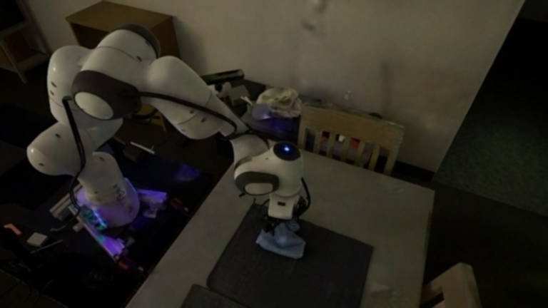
Query: the camera and the chair at 331,117 less than 0.6 m apart?
Result: no
Query: How far is point 372,201 from where the picture was taken? A rough figure will do.
Result: 1.2 m
Query: How far from the chair at 331,117 is point 339,48? A rough figure will do.
Result: 0.7 m
Query: How far back from the lens is point 349,96? A rough figure will do.
Result: 2.1 m
Query: How far is point 442,210 from where the picture was taken? A rough figure will do.
Result: 2.1 m
Query: Determine whether point 331,230 or point 359,100 is closer to the camera.
Result: point 331,230
Query: whats closer to the camera point 247,244 or point 339,48
Result: point 247,244
